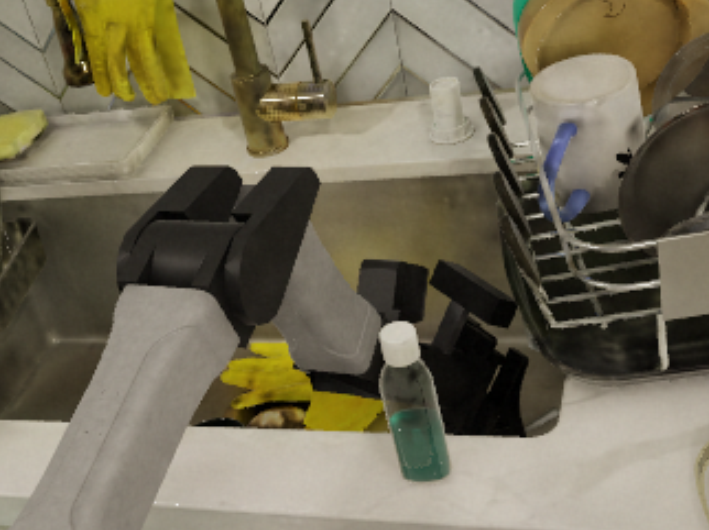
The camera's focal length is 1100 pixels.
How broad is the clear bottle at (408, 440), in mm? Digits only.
33
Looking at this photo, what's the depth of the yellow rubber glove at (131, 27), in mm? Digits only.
1174
